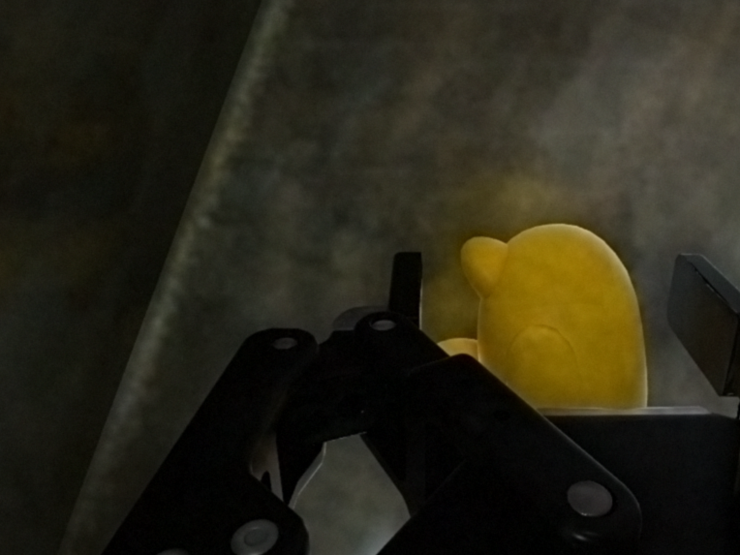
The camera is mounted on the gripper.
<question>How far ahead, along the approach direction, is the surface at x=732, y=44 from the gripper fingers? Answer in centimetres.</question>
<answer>Still 2.3 centimetres.</answer>
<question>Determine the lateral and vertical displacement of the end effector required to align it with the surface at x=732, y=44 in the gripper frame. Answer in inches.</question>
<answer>The in-plane displacement from the gripper axis to the surface at x=732, y=44 amounts to 2.2 inches right and 2.4 inches up.</answer>
